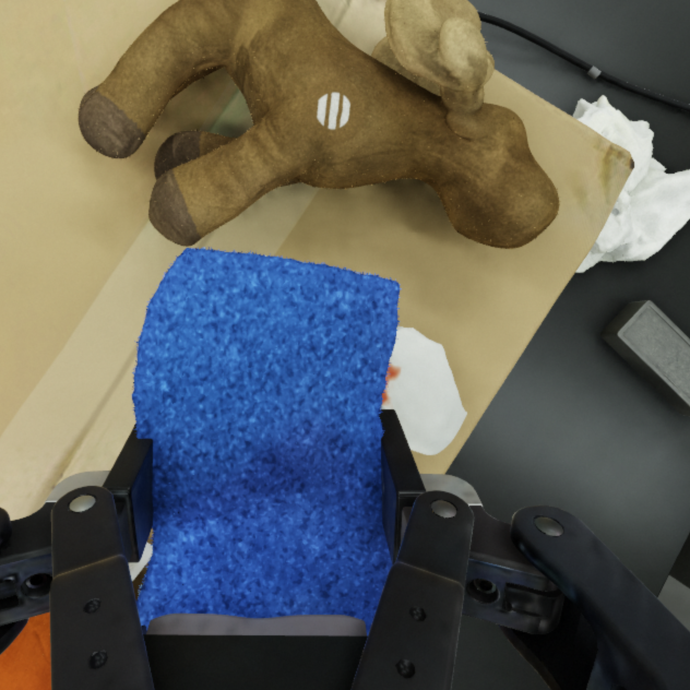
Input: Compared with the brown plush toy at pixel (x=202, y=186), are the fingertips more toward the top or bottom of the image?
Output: bottom
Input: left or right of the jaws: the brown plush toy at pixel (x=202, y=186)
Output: left
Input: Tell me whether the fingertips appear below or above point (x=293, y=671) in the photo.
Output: above
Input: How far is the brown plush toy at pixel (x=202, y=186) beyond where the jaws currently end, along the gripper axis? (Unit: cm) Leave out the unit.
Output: 9.7
